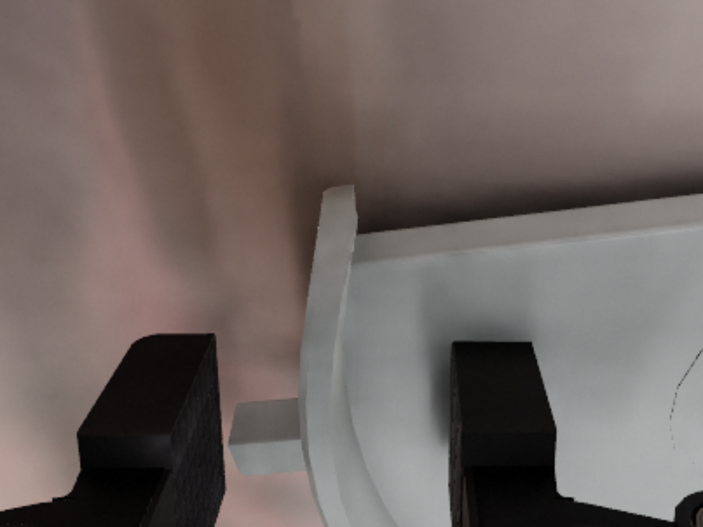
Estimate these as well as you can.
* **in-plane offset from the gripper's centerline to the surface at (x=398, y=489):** Right 0.6 cm, down 1.4 cm.
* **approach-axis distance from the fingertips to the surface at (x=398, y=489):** 0.9 cm.
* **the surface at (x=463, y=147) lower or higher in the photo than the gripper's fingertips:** Higher.
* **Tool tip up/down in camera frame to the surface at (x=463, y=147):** Up.
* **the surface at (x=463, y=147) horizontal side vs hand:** Right.
